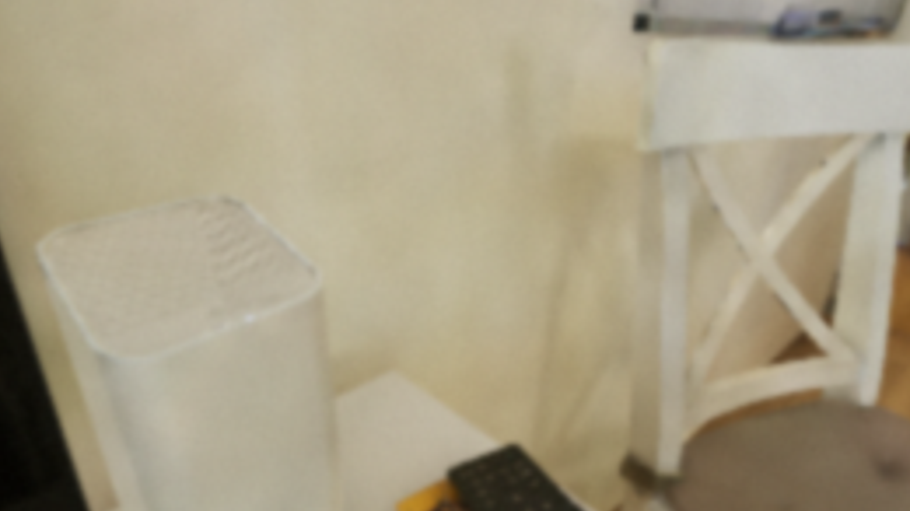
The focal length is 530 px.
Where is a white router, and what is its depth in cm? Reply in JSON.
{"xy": [194, 323], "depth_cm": 22.5}
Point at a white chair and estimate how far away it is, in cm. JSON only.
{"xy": [897, 96], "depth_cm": 60.9}
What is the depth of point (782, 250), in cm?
136.0
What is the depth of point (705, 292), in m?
1.091
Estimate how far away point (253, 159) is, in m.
0.393
